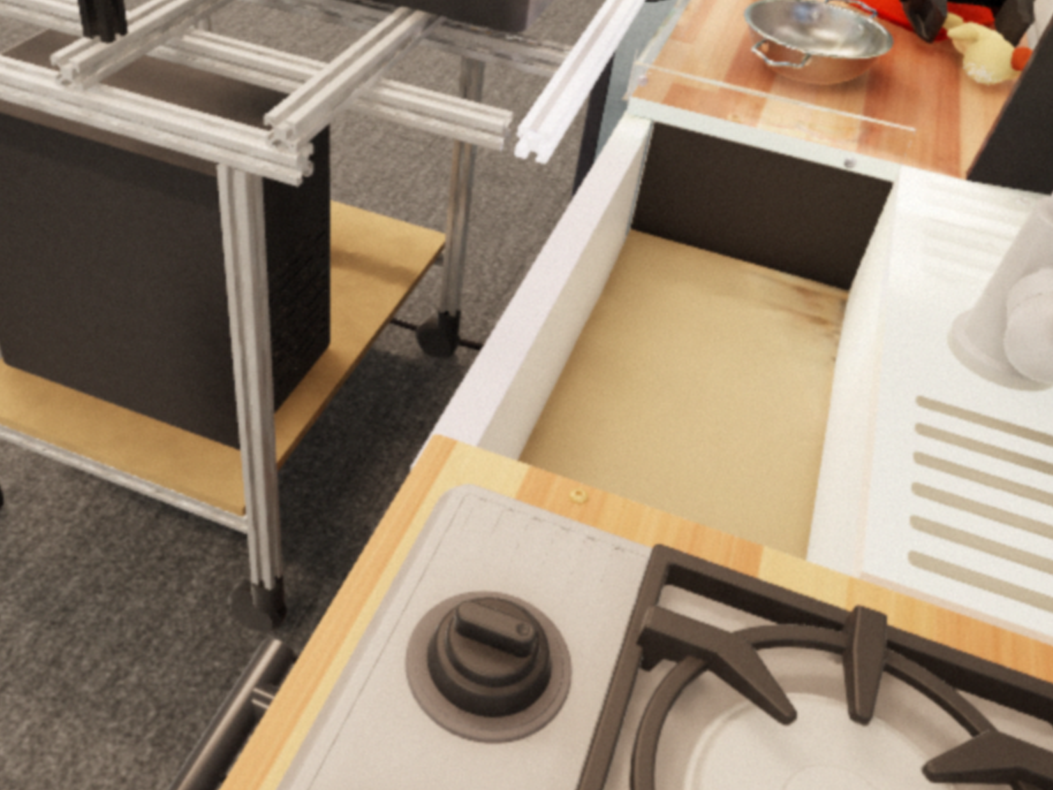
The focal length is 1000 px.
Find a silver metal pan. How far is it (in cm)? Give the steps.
Location: (840, 52)
Edges: (751, 42), (892, 38)
Apparent span = √((892 - 751)² + (42 - 38)²) = 141 px
True span ≈ 9.0 cm
Depth = focal length × true span / apparent span = 1000 × 9.0 / 141 = 63.8 cm
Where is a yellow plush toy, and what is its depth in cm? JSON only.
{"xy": [1006, 64], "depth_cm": 66.2}
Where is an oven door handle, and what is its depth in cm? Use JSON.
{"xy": [253, 683], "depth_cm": 35.1}
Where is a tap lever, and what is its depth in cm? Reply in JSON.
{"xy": [1036, 349], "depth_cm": 37.9}
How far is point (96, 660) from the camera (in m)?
0.858
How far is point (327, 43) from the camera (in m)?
1.852
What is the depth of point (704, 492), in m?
0.497
